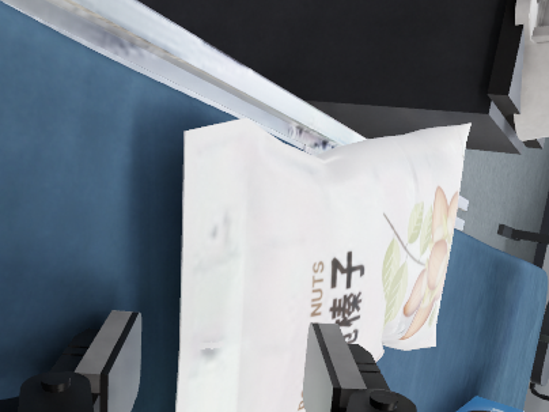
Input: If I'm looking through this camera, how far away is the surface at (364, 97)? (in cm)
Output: 49.6
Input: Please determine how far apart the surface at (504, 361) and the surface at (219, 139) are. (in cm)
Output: 60.9
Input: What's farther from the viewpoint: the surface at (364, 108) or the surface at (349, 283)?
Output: surface at (364, 108)
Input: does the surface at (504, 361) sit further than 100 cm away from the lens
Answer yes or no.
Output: no
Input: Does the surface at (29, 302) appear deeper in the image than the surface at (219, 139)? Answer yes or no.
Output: no
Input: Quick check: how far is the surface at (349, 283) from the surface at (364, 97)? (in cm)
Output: 32.0
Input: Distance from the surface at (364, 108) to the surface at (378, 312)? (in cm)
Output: 31.3
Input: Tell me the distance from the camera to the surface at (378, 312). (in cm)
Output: 21.6
